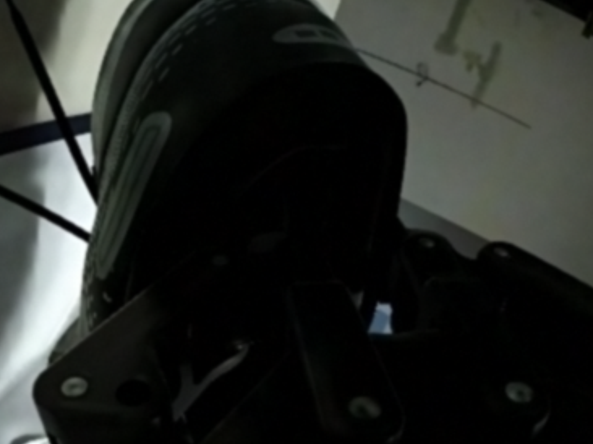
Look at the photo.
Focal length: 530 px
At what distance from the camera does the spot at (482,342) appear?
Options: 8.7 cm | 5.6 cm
8.7 cm
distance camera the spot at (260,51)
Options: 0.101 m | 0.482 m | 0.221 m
0.101 m
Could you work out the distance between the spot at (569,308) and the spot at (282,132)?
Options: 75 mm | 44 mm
75 mm
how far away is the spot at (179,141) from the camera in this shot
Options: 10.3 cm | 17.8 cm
10.3 cm
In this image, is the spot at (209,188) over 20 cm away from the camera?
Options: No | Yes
No
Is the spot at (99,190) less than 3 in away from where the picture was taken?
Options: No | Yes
No
